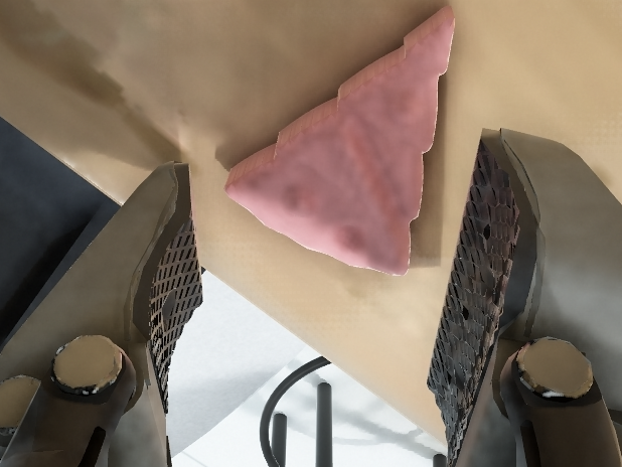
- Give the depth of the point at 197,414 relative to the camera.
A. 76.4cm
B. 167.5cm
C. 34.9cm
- A
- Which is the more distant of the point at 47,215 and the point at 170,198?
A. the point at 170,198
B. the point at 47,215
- B
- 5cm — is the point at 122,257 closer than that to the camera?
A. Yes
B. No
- B
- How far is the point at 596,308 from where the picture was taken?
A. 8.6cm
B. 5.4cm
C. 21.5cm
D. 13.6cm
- A
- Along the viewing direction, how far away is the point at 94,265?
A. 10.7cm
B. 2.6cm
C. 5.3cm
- A
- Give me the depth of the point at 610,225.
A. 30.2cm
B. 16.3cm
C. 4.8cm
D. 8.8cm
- D
